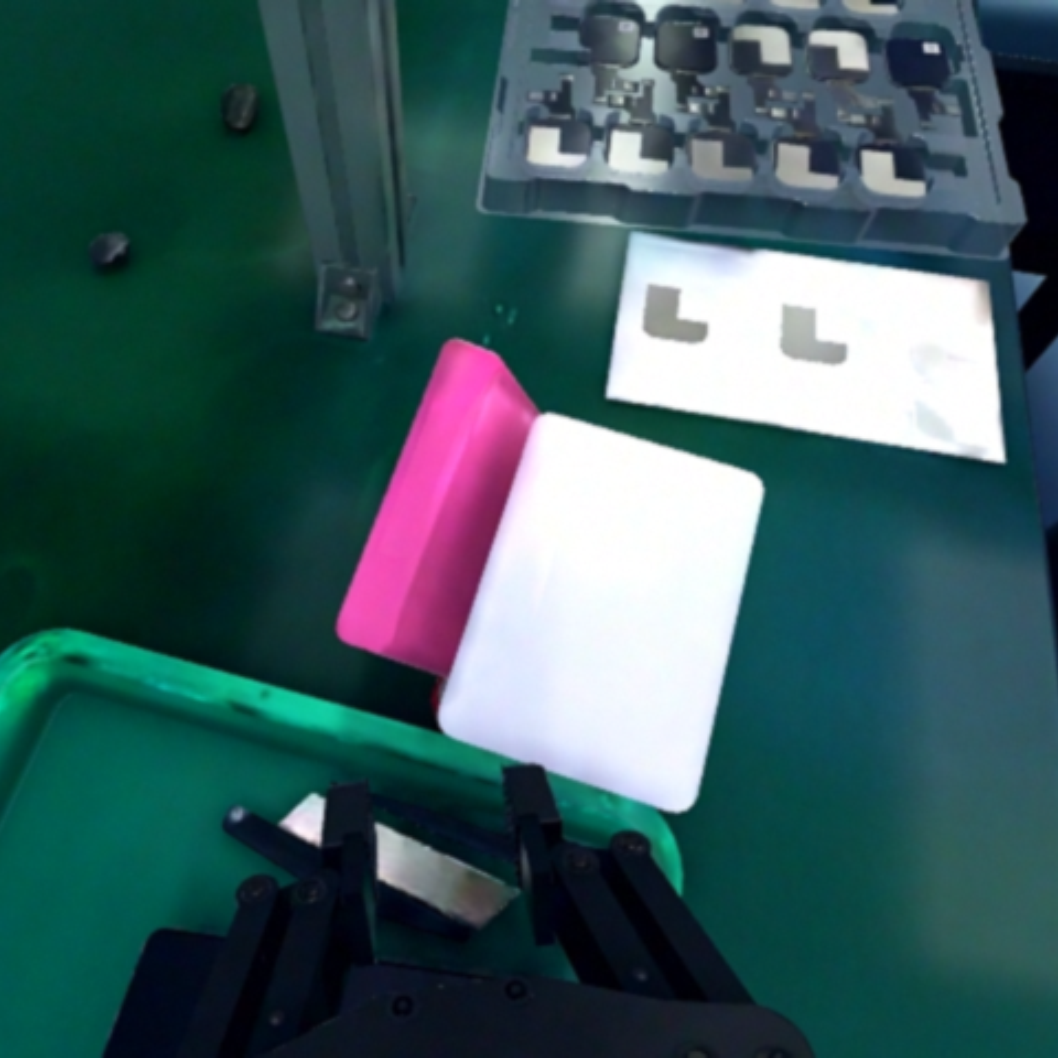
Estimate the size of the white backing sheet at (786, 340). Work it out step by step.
Physical size ≈ 19.1 cm
Endpoints: (617, 316), (998, 372)
Apparent size = √((998 - 617)² + (372 - 316)²) = 385 px
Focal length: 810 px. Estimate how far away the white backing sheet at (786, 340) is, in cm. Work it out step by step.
Depth = focal length · physical size / apparent size = 810 · 19.1 / 385 = 40.2 cm
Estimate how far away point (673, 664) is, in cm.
21.2
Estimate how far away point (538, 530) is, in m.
0.23
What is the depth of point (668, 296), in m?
0.43
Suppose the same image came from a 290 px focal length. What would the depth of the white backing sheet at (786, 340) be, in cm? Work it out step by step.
Depth = focal length · physical size / apparent size = 290 · 19.1 / 385 = 14.4 cm
